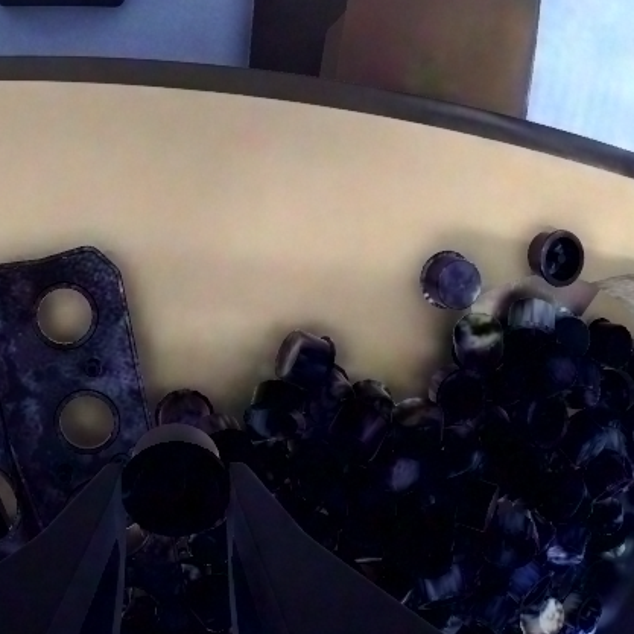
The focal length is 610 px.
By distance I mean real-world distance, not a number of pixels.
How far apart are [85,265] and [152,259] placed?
22mm

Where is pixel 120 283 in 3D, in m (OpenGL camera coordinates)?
(-0.062, 0.011, -0.185)

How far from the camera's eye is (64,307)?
0.619 feet

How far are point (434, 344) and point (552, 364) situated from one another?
44 mm

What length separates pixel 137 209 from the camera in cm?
18.7

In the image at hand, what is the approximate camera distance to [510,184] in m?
0.213

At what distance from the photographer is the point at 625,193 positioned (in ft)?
0.740

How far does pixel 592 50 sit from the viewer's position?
15.28 inches

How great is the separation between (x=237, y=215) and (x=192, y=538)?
11.4cm

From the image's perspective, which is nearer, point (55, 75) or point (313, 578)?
point (313, 578)

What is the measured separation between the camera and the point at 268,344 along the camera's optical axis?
0.206 meters

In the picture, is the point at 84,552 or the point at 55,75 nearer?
the point at 84,552

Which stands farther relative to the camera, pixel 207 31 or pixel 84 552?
pixel 207 31

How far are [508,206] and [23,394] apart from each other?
0.182m

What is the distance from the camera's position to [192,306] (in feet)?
0.649

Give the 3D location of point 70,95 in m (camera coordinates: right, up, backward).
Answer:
(-0.076, 0.073, -0.175)

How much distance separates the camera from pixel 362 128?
198 millimetres
